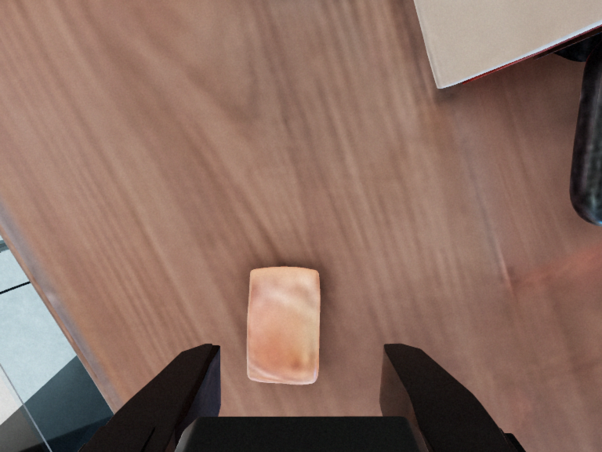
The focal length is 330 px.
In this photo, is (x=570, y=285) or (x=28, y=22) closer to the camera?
(x=28, y=22)

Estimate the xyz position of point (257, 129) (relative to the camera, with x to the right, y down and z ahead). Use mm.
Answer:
(-17, -38, 133)

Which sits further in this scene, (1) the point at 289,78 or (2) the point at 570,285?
(2) the point at 570,285

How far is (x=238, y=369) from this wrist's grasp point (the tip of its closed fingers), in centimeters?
5.9

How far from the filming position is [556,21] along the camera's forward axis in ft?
0.234

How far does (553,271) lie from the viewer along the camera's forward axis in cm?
14.9

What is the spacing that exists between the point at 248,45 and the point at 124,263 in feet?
0.337

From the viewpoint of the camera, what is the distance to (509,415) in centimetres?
16.3

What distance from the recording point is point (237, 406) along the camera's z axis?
0.158 m

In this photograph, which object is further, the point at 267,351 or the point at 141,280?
the point at 141,280

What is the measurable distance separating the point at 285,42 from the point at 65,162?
10.0cm

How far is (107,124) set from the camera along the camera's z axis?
0.131 meters

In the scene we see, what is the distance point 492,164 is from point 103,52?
16.0cm

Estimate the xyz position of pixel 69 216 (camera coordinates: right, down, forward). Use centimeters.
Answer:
(-9.6, -0.4, 13.8)

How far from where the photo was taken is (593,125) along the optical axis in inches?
3.75

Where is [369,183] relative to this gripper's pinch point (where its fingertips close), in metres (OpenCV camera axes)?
(0.029, -0.065, 0.031)

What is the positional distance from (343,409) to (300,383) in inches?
1.76

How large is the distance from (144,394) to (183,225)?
7.4 cm

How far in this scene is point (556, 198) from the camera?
0.465ft

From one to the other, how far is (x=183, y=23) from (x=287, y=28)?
0.128 ft

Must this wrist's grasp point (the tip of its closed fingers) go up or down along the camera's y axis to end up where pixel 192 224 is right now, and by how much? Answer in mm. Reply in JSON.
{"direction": "up", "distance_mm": 48}

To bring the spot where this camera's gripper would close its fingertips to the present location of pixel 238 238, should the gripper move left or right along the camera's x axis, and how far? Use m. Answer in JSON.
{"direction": "left", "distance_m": 0.026}

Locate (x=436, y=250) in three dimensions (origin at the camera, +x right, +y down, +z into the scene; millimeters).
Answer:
(59, 11, 145)

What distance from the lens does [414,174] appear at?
0.138 meters

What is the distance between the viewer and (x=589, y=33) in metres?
0.089
